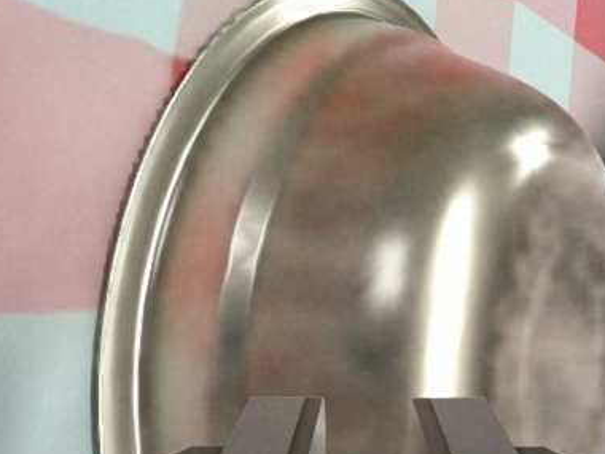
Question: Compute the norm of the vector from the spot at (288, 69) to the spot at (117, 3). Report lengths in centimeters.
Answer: ~3.1 cm

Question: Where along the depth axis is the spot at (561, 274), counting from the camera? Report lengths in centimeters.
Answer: ~18.8 cm

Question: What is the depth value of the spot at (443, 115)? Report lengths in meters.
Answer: ~0.175 m

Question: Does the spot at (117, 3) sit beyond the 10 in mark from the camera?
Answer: No

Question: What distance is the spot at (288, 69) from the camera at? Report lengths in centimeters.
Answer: ~18.1 cm

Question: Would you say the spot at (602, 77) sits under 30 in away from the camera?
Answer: Yes

